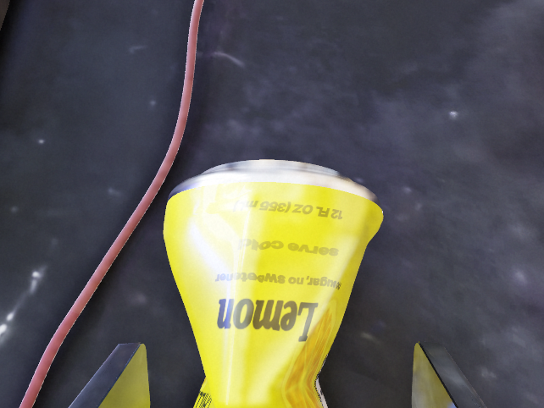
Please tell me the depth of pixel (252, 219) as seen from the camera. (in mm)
approx. 97 mm
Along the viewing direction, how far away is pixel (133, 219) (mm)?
approx. 167 mm
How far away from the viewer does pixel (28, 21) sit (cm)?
approx. 19.8 cm
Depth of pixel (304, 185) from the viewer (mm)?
approx. 103 mm
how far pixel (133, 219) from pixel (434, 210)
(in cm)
approx. 12.4 cm
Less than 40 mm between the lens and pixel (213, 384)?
no
